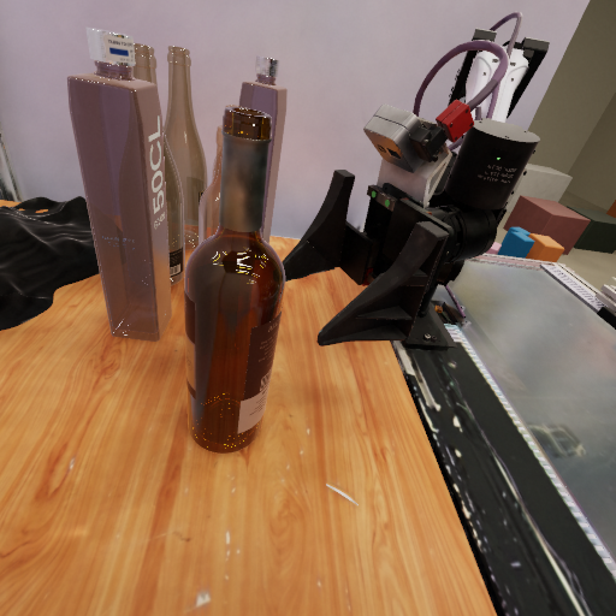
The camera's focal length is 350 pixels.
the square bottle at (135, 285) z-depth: 0.40 m
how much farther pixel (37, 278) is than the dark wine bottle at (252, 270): 0.26 m
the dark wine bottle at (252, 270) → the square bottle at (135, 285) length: 0.22 m
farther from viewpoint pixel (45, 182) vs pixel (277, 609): Pixel (45, 182)
